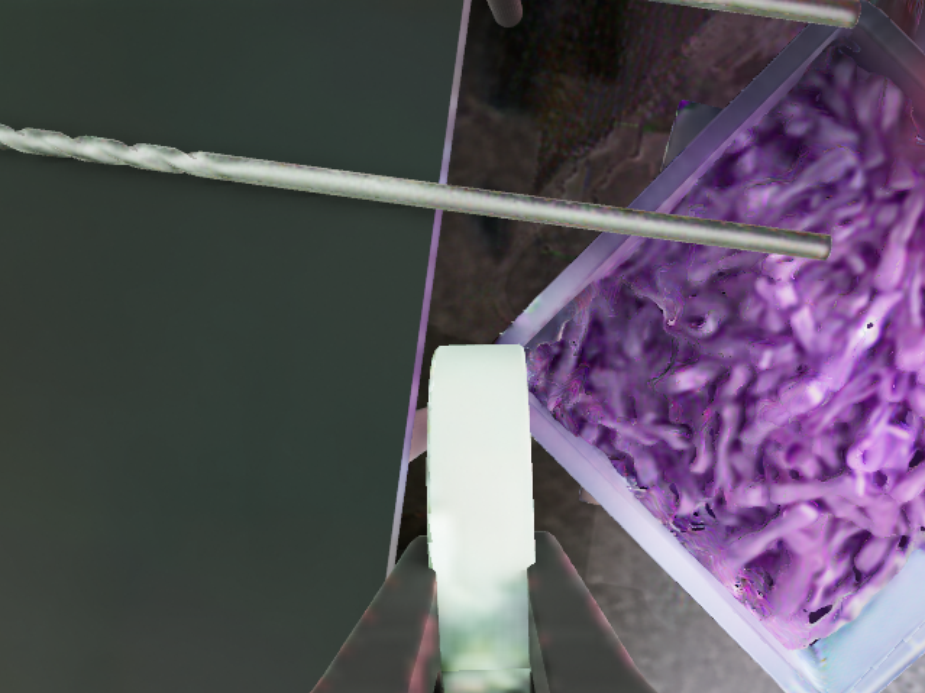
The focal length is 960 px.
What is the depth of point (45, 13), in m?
0.205
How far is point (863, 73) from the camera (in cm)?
55.0
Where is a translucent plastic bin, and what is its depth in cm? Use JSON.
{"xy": [863, 672], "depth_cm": 54.9}
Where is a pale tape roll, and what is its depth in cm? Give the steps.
Position in the image: (491, 550)
Endpoints: (427, 533), (533, 529)
Size in pixels = sqrt((533 - 427)^2 + (533 - 529)^2) = 106 px
Physical size: about 1.1 cm
Distance = focal length * physical size / size in pixels = 960 * 1.1 / 106 = 10.0 cm
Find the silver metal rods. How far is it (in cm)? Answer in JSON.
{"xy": [666, 227], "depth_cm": 19.3}
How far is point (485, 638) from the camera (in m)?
0.100
